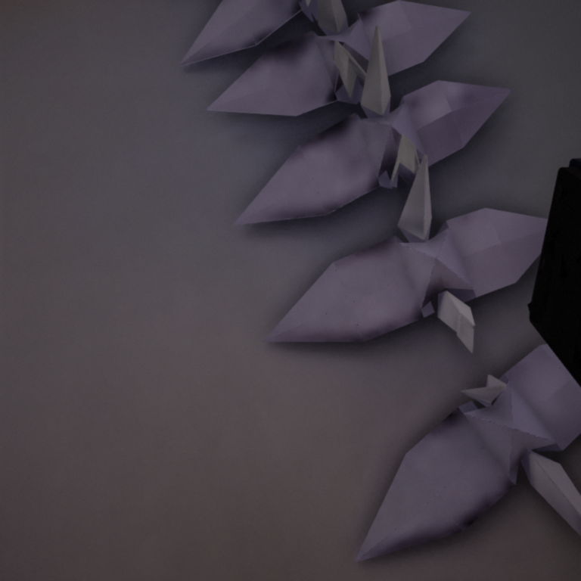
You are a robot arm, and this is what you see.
Looking at this photo, would you say the paper crane located at (548,419) is nearer to the camera than the point at (296,98)?
Answer: yes
Relative to the camera, is the point at (385,310) nearer than the point at (259,38)?
Answer: yes
Could you estimate how far the point at (434,41) is from the camera? Answer in a sentence.
Answer: The point at (434,41) appears at a camera distance of 17.7cm.
Which of these is closer to the viewer: the point at (247,102) or the point at (427,269)? Answer in a sentence.
Answer: The nearer to the camera, of the point at (247,102) and the point at (427,269), is the point at (427,269).
Find the distance between the point at (476,91) and the camera. Answer in a sentence.
Answer: The point at (476,91) appears at a camera distance of 17.2cm.
